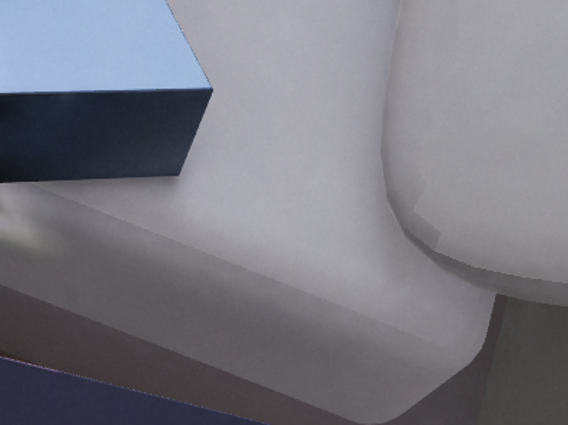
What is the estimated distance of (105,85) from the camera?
2.296ft

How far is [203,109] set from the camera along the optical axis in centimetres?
73.8

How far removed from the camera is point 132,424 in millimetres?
702

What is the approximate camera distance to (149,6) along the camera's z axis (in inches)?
28.61

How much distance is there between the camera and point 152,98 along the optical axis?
0.714 m

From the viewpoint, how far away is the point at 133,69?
2.323 feet

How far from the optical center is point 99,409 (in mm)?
701

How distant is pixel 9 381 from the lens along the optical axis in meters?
0.695
